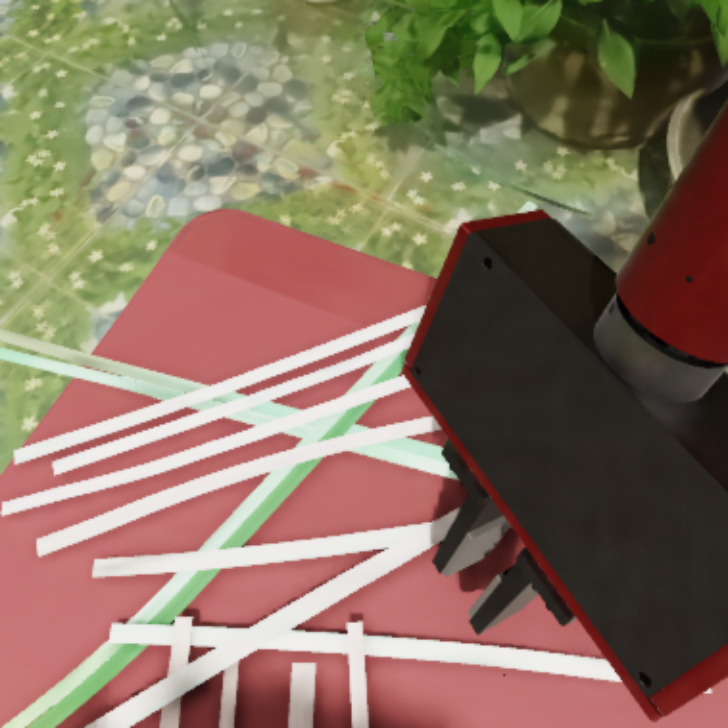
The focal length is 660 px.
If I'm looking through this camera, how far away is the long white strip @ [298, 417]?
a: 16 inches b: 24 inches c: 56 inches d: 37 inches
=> a
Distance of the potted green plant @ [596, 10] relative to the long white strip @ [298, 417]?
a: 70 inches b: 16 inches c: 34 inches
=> c
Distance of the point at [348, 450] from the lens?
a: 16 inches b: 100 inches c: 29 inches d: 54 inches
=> a
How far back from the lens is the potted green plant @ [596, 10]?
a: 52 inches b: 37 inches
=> b
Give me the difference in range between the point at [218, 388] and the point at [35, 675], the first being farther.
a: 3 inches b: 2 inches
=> b
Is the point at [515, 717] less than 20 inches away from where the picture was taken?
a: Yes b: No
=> a
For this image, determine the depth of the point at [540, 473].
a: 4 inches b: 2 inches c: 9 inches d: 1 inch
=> c
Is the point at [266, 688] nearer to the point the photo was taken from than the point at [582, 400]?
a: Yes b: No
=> b
